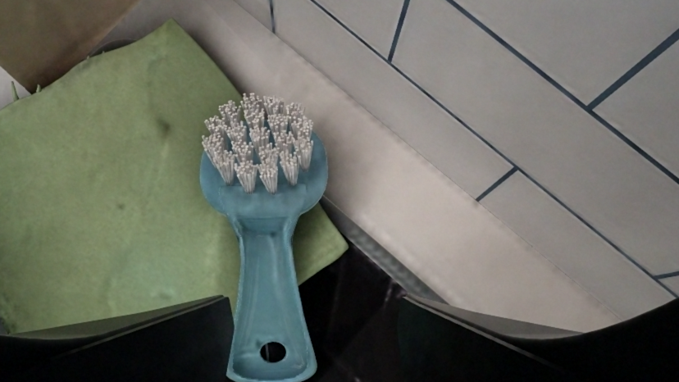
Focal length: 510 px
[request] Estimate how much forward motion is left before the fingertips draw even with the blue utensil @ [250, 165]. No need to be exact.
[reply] 4 cm
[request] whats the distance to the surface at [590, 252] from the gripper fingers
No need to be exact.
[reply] 9 cm
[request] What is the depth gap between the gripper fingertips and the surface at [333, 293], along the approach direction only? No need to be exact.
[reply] 4 cm
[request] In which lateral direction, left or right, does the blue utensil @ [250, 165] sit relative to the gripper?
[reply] left
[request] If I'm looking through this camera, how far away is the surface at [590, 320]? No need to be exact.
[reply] 18 cm
